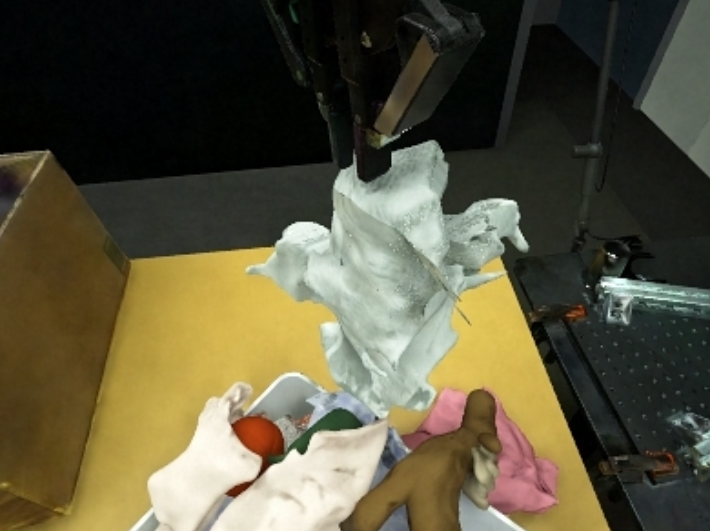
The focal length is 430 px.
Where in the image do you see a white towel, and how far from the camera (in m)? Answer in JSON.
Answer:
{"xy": [397, 331], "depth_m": 0.315}

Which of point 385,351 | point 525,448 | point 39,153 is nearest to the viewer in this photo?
point 385,351

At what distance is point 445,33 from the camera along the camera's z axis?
0.530 ft

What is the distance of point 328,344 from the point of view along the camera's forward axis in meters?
0.478

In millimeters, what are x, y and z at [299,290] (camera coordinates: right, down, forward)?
(-45, 22, 381)

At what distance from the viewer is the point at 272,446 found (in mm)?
438

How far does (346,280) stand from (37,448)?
51.0 cm

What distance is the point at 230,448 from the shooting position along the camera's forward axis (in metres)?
0.414

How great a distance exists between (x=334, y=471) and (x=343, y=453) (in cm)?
1.9

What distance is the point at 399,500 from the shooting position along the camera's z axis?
0.391 m

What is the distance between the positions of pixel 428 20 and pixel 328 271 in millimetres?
201

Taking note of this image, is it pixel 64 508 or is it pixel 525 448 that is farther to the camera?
pixel 64 508

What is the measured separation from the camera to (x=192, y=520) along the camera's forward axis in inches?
16.41

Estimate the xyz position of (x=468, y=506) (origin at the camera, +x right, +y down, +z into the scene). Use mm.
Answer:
(125, 259, 437)

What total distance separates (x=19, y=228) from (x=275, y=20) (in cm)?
56.5

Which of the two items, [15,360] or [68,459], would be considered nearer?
[15,360]

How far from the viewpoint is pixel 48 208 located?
69.2 cm

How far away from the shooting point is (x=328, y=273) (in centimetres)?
33.3
